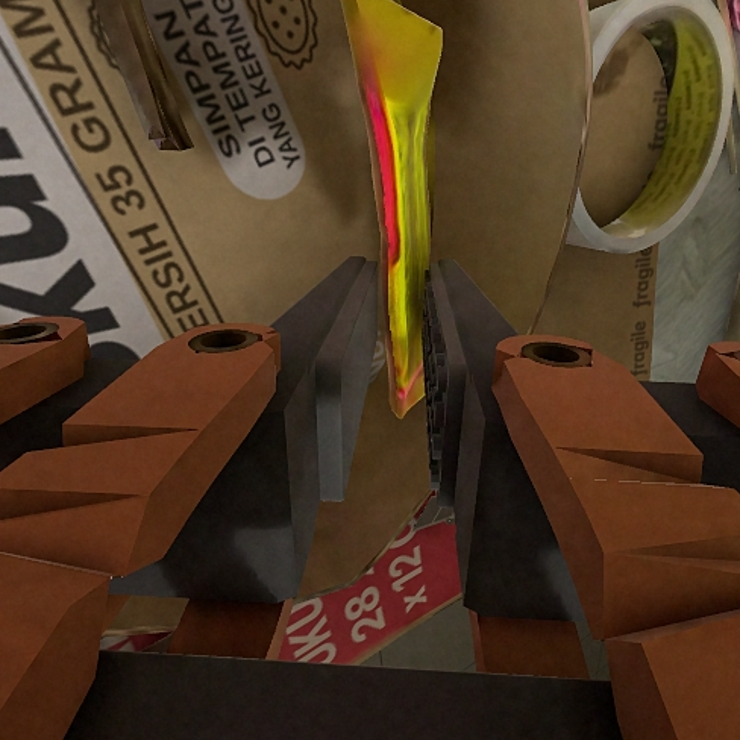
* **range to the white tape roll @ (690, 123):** 18.9 cm.
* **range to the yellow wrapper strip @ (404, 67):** 8.3 cm.
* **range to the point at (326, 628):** 22.4 cm.
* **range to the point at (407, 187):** 9.2 cm.
